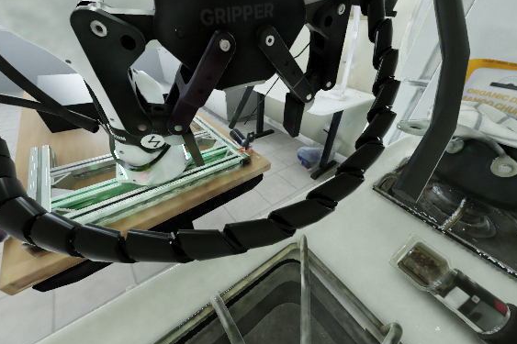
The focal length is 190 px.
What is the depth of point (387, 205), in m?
0.30
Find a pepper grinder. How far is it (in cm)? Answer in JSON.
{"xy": [477, 310], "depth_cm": 15.9}
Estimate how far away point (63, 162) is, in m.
0.56
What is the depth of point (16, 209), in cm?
6.0
